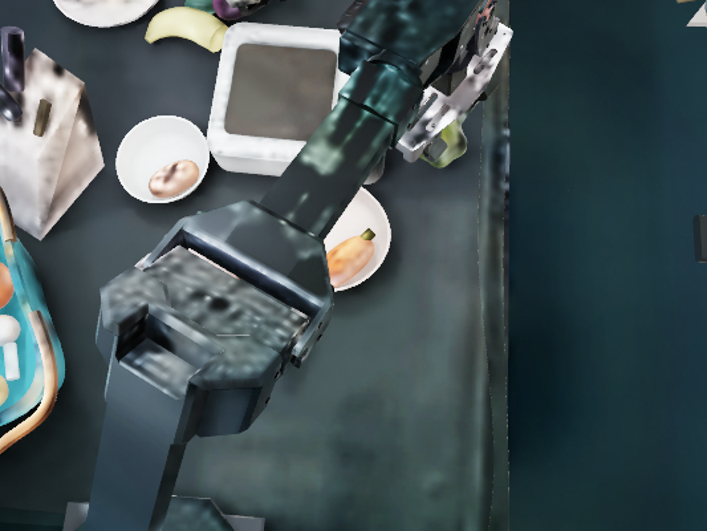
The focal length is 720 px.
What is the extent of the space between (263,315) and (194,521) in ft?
1.160

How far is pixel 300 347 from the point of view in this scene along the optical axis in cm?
38.8

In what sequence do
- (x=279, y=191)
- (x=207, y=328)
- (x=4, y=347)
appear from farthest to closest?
(x=4, y=347) > (x=279, y=191) > (x=207, y=328)

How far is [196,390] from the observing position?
1.135 feet

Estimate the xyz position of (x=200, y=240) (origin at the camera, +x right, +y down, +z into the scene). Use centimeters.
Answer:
(-8.8, -1.4, 41.7)

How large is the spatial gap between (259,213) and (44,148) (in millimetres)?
393

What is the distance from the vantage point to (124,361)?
356 millimetres

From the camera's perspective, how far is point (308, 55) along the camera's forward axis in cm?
77.1

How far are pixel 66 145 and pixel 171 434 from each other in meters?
0.448

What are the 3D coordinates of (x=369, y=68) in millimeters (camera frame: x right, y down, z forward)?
(11, -130, 477)

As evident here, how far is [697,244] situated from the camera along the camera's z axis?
1.041 meters

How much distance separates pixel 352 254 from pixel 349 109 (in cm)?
27.0

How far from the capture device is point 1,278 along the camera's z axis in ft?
2.388

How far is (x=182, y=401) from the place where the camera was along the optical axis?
0.348 metres

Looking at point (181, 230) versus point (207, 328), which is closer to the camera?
point (207, 328)

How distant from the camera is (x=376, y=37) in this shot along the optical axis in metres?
0.483

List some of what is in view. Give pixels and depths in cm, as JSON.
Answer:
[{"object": "off-white wedge-shaped block", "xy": [28, 166], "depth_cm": 73.0}, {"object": "yellow banana", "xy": [198, 32], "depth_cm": 80.0}, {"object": "orange carrot", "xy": [346, 264], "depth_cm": 71.9}, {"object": "brown food", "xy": [174, 173], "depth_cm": 76.0}]

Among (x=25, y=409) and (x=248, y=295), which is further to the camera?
(x=25, y=409)
